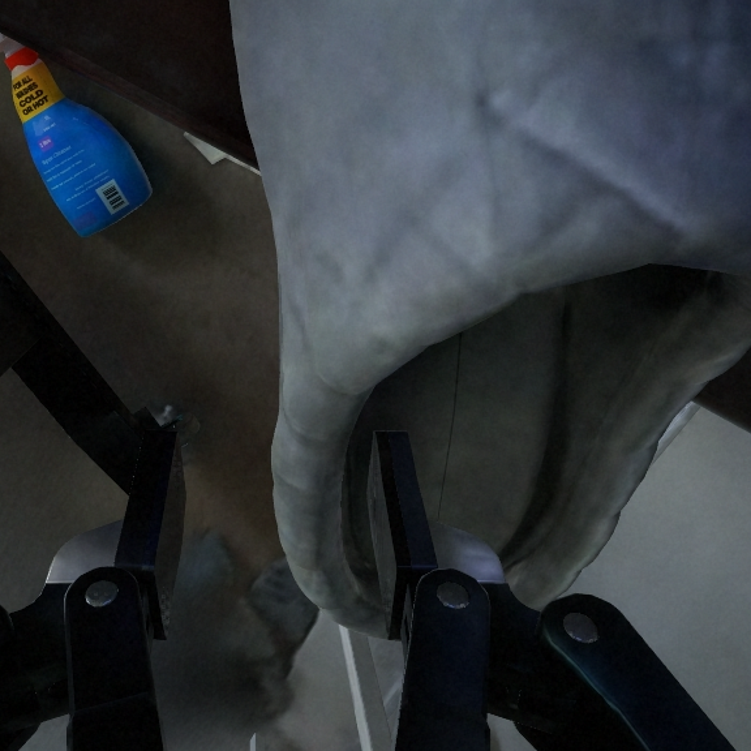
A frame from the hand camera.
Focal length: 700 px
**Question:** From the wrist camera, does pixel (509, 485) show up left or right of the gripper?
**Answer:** right

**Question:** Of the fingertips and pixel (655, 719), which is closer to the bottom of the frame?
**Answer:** pixel (655, 719)

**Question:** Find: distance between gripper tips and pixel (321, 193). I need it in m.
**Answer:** 0.060 meters

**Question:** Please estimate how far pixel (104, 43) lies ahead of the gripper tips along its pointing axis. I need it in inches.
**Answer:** 2.7 inches

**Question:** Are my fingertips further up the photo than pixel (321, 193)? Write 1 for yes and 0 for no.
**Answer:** 0

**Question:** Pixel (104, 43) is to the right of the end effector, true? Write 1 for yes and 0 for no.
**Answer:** 0

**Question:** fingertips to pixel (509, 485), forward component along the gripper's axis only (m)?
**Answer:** 0.018 meters

